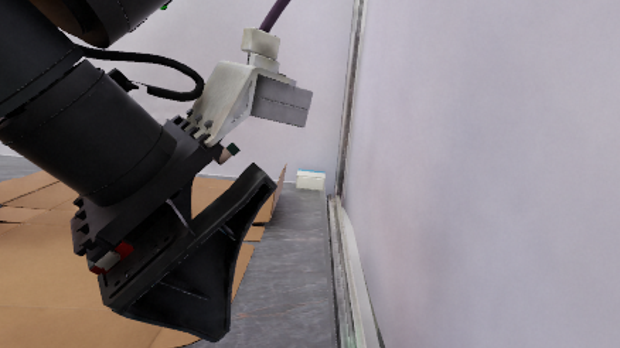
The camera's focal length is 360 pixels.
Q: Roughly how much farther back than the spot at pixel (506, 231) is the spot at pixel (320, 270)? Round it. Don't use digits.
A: thirty-one centimetres
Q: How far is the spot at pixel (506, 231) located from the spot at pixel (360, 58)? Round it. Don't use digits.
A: seventy centimetres
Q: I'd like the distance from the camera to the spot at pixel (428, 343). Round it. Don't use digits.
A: thirty centimetres
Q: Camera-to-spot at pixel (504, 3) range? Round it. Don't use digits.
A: twenty-two centimetres
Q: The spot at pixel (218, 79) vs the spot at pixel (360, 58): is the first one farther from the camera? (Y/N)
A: N
